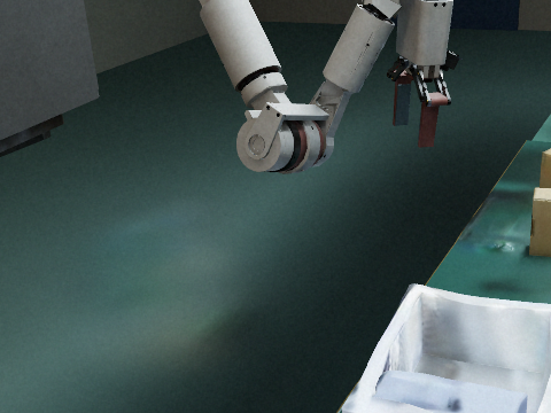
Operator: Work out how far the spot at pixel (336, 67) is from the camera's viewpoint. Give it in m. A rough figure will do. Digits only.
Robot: 1.0
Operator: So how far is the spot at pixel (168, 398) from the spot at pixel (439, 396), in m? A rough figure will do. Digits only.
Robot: 1.5
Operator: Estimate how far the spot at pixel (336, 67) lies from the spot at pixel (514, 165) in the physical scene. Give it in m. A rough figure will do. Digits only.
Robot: 0.9
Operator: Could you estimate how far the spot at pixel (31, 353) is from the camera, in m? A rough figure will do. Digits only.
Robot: 2.5
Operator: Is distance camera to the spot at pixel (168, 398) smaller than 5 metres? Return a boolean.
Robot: true
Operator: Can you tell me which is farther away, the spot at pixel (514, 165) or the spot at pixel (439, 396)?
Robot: spot at pixel (514, 165)
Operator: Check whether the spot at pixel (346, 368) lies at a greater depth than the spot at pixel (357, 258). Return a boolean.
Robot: false
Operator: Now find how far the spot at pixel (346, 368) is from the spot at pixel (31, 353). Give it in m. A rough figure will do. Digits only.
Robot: 1.0
